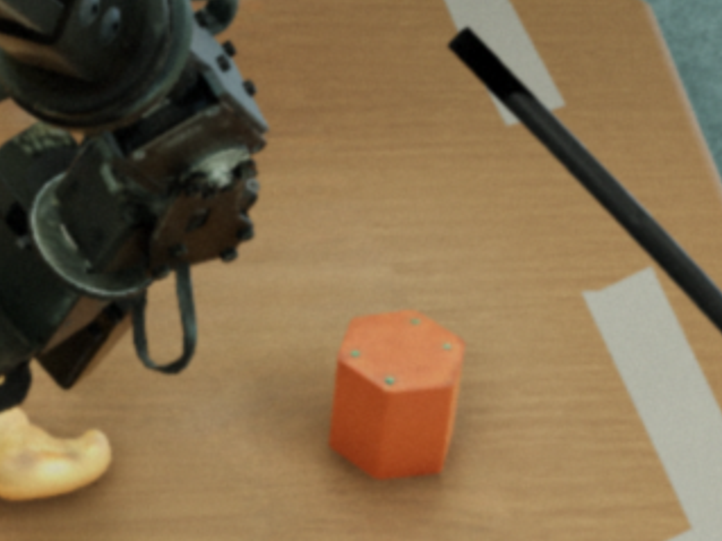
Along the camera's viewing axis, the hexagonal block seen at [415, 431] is 78.9 centimeters out.
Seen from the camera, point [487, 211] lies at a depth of 92.1 centimeters.
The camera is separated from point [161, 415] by 81.6 centimeters.
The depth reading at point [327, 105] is 96.8 centimeters.
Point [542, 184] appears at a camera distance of 93.8 centimeters.
